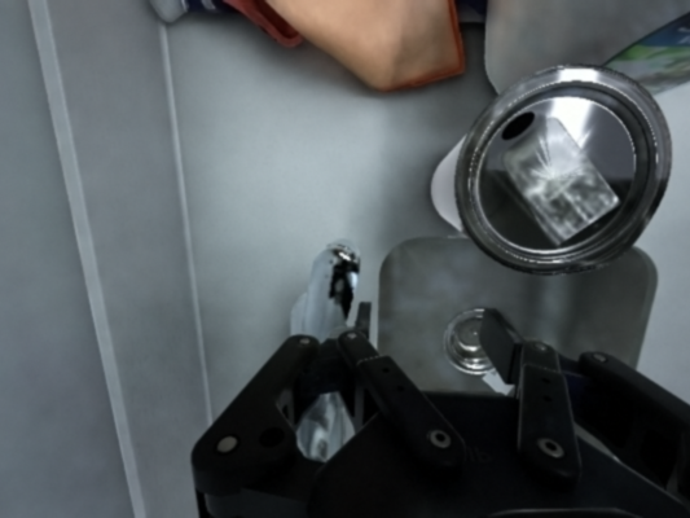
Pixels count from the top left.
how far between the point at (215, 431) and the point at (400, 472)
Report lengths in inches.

1.8 inches

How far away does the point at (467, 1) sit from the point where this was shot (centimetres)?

22.2 centimetres

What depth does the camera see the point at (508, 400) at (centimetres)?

8.6 centimetres

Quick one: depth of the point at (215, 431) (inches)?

2.9 inches

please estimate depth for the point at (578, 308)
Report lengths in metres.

0.374 metres

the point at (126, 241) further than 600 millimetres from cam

no

